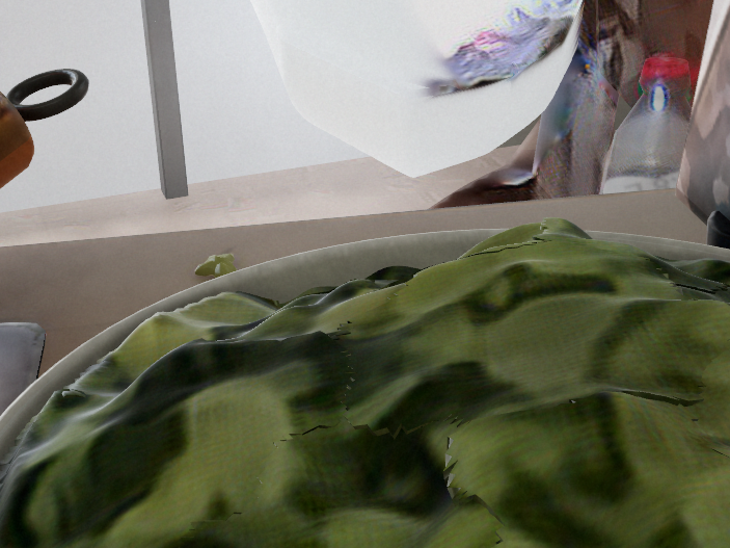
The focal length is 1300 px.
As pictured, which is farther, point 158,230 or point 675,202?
point 158,230

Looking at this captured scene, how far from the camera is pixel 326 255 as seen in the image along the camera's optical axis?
238mm

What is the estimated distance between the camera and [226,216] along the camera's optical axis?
214.4 centimetres

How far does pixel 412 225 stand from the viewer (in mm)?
433

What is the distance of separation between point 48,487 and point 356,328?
0.153ft

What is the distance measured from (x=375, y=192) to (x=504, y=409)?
6.800 ft

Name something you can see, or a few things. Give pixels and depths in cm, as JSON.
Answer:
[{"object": "chopped greens", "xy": [415, 371], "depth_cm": 16.3}]

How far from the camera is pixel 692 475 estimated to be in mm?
137

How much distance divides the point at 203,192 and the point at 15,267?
6.039 feet

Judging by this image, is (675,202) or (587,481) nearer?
(587,481)

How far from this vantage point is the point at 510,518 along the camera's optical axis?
0.136 m

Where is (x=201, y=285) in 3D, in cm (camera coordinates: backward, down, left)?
(-22.7, 0.2, 2.9)

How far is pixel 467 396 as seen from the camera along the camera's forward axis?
0.510ft

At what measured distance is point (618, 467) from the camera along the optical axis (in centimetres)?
13.8

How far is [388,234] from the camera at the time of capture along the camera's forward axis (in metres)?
0.427

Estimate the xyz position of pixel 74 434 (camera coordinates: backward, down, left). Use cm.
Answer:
(-17.6, 2.2, 3.9)

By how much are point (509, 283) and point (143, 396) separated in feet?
0.172

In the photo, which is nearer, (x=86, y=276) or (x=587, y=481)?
(x=587, y=481)
